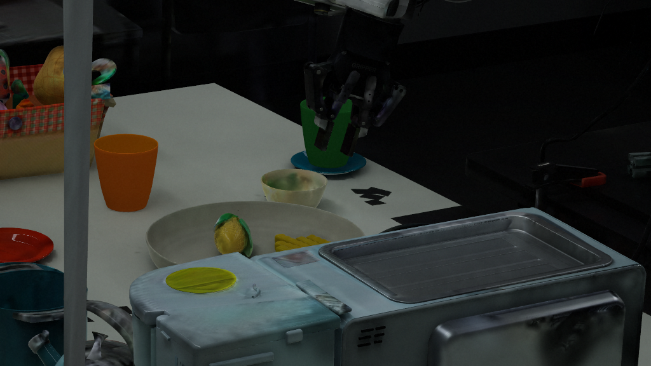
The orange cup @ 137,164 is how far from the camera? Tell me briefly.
Looks like 8.5 ft.
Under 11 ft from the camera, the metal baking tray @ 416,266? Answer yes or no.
Yes
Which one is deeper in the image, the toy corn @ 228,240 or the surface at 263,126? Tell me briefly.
The surface at 263,126 sits farther back.
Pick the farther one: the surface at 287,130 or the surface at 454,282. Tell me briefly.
The surface at 287,130, I'd say.
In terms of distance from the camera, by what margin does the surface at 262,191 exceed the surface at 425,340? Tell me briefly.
Just about 2.9 ft.
